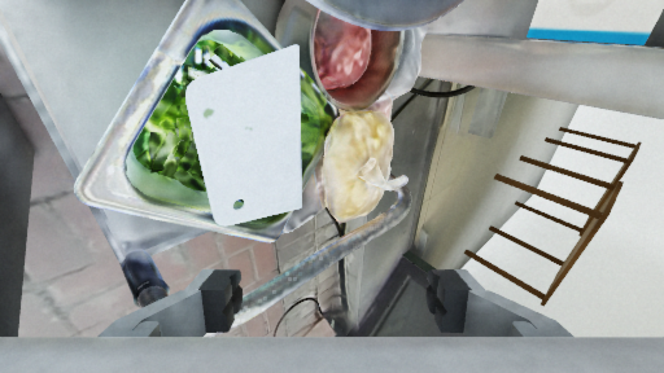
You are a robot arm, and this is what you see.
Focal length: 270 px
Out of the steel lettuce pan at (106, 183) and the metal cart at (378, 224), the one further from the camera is the metal cart.
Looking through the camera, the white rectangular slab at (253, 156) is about 22.0 centimeters away.
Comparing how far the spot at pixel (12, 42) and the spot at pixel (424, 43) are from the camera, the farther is the spot at pixel (424, 43).
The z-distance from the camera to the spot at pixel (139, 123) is 16.1 centimeters.
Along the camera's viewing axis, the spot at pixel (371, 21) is 12.8 centimeters out.
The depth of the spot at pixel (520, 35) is 31.3 centimeters.
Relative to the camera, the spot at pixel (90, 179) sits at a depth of 15.6 centimeters.
